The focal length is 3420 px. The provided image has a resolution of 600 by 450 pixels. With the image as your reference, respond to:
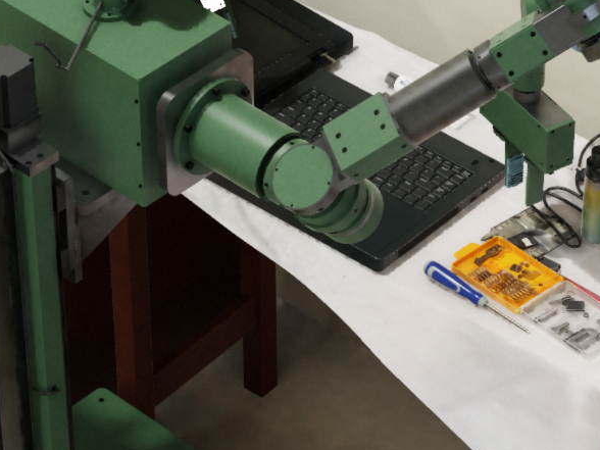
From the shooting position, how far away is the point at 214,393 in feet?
17.791

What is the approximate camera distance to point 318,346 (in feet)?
18.069

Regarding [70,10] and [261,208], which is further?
[261,208]

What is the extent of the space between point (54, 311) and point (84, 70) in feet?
1.073

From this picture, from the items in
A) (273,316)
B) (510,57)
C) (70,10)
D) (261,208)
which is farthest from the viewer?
(273,316)

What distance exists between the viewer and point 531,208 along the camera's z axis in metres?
4.593

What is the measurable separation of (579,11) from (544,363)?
594mm

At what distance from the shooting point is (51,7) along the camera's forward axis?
4260 mm

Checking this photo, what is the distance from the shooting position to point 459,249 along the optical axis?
4.534 m

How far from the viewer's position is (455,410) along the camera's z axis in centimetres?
442.9

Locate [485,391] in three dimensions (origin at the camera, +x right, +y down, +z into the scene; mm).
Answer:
(238, 214, 4407)

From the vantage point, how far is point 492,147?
15.424ft

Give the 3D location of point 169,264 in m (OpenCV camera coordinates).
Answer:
(-0.204, 0.062, 5.354)

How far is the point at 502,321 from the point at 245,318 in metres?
0.933

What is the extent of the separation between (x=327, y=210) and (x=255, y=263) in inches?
46.10

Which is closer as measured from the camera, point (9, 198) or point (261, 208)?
point (9, 198)

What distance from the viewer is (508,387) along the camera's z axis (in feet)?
14.406
